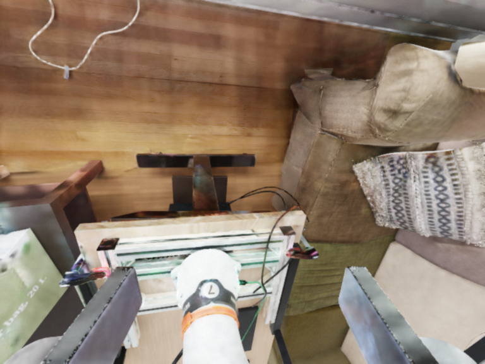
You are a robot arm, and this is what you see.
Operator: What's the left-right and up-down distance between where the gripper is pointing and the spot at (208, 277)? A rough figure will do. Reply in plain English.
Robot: It needs 0.08 m left and 0.30 m down.
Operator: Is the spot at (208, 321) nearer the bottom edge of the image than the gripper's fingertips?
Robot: Yes.
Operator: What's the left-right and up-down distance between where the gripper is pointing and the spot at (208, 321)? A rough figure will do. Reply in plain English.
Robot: It needs 0.06 m left and 0.31 m down.
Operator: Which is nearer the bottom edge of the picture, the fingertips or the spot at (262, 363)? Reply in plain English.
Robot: The spot at (262, 363) is nearer the bottom of the picture than the fingertips.
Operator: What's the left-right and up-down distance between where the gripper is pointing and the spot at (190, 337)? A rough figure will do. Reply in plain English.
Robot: It needs 0.09 m left and 0.33 m down.
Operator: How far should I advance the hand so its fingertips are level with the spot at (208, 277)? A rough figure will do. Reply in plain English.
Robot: About 0.29 m, forward only.
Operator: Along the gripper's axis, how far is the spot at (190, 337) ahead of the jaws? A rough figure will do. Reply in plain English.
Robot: About 0.17 m.
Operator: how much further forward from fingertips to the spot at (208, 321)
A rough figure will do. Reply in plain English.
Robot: About 0.19 m, forward only.
